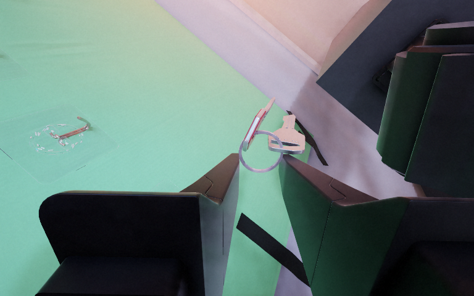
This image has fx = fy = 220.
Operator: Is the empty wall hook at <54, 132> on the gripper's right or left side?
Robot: left
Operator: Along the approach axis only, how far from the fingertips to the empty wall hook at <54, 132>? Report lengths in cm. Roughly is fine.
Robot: 5
